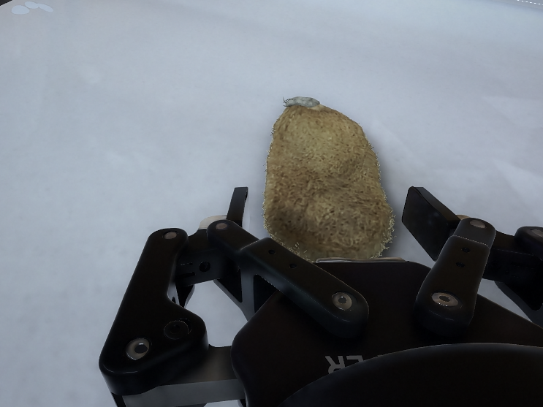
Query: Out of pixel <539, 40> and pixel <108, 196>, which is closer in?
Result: Pixel <108, 196>
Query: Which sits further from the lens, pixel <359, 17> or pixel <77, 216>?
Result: Pixel <359, 17>
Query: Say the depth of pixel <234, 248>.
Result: 10.2 cm
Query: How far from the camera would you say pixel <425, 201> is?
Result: 14.1 cm
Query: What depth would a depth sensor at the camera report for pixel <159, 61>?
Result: 29.5 cm
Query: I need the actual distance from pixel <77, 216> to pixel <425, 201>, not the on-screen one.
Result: 20.4 cm
